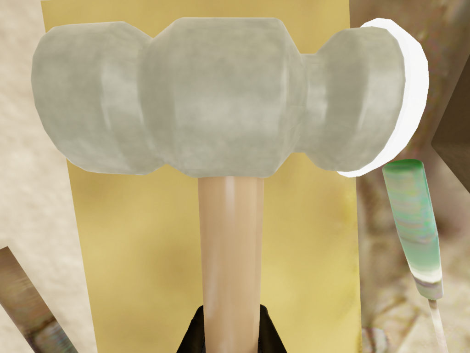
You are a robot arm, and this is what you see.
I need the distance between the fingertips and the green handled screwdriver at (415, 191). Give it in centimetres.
about 11.0 centimeters

